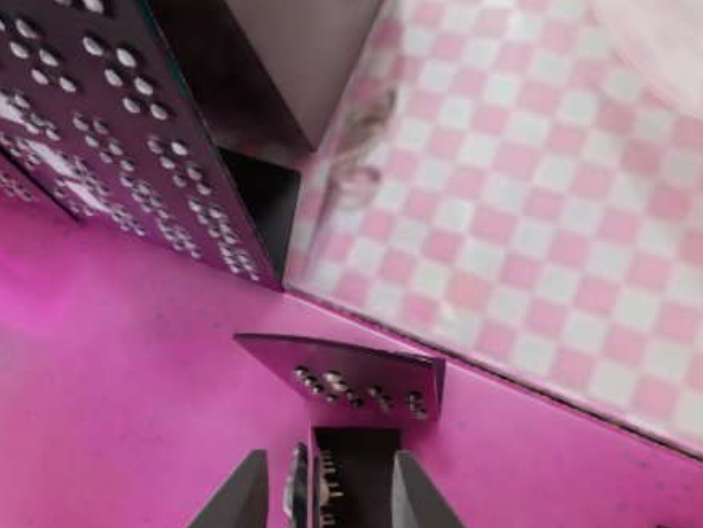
How much depth separates the spot at pixel [174, 214] from the spot at pixel [401, 49]?
Around 48 millimeters.
Please identify which of the stud display stand near [346, 380] and the large black stud display near [34, 50] is nearest the camera.
The large black stud display.
is the camera less than 100 millimeters away from the spot at pixel [92, 211]
Reply YES or NO.
NO.
Which object, the spot at pixel [439, 74] or the spot at pixel [53, 65], has more distance to the camera?
The spot at pixel [439, 74].
Depth to the spot at pixel [290, 202], please.
Around 233 millimeters.
How much distance lies between the spot at pixel [290, 202] and the stud display stand near [346, 380], point to point?
Around 100 millimeters.
What is the distance between the camera and the spot at pixel [353, 103]?
Around 242 millimeters.
